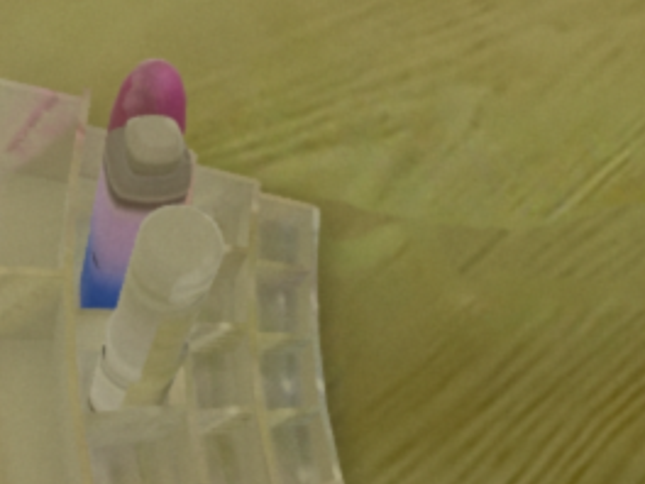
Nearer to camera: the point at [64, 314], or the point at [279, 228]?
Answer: the point at [64, 314]
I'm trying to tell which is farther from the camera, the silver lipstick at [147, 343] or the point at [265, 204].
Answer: Looks like the point at [265, 204].
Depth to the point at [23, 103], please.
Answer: It's about 10.4 inches away.
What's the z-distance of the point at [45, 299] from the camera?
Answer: Maybe 9.7 inches.
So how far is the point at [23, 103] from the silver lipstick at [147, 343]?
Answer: It's about 3.3 inches.
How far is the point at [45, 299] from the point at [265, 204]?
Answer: About 3.1 inches apart.
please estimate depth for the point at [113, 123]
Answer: Roughly 9.7 inches.
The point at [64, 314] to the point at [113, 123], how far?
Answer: They're about 1.9 inches apart.
